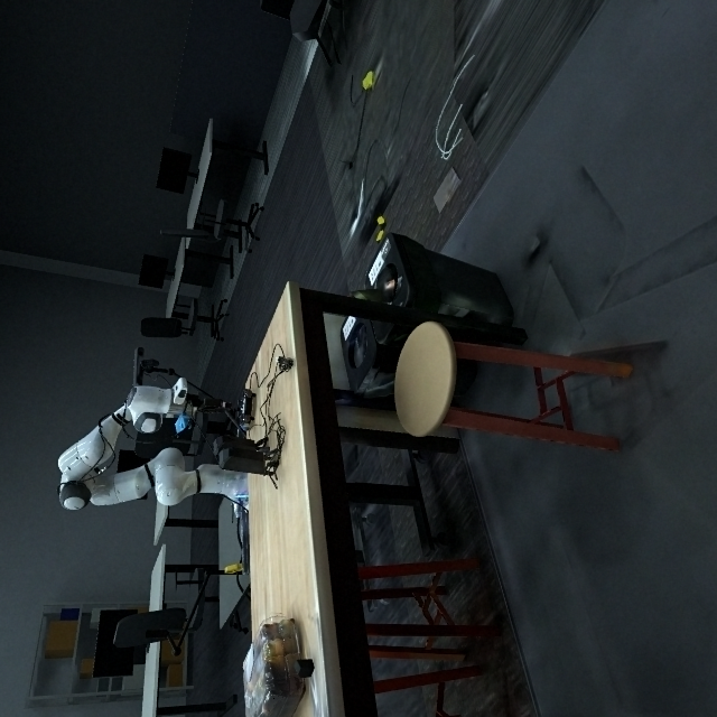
At what distance from the camera does the stool @ [428, 359] appear?
(1) 3.17 m (2) 1.71 m (3) 0.50 m (4) 0.92 m
(2) 1.71 m

Could you estimate how far the spot at [445, 602] is from the camera?
(1) 1.36 m (2) 2.62 m (3) 9.75 m (4) 5.06 m
(2) 2.62 m

Let me know the depth of the spot at [672, 252].
(1) 0.83 m (2) 1.79 m
(2) 1.79 m

How far away does the spot at [626, 77] sit from the point where this was shot?
(1) 0.44 m (2) 2.06 m (3) 4.45 m (4) 0.95 m
(2) 2.06 m

nearer the camera? the spot at [325, 702] or the spot at [701, 366]
(1) the spot at [701, 366] (2) the spot at [325, 702]
(2) the spot at [325, 702]

What's the depth to the spot at [524, 118]?
(1) 2.58 m (2) 1.24 m
(1) 2.58 m

